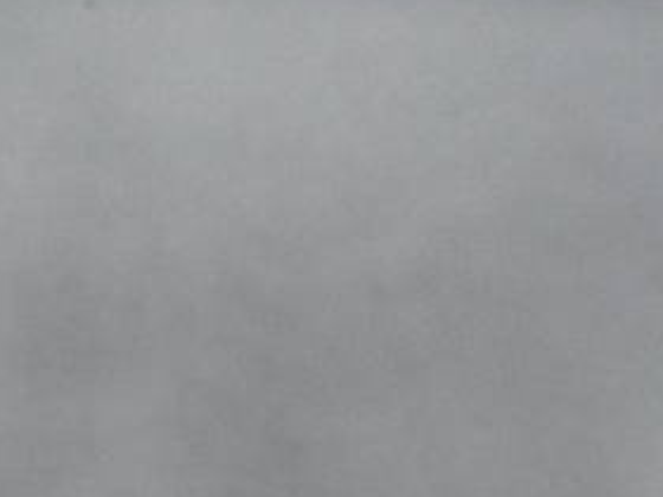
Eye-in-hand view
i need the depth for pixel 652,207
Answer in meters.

0.275 m

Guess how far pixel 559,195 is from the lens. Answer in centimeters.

27.7 cm

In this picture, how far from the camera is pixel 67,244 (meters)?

0.279 m

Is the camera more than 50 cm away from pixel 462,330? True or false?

False

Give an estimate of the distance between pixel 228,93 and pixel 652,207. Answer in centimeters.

11.1 cm

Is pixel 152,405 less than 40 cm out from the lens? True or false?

True

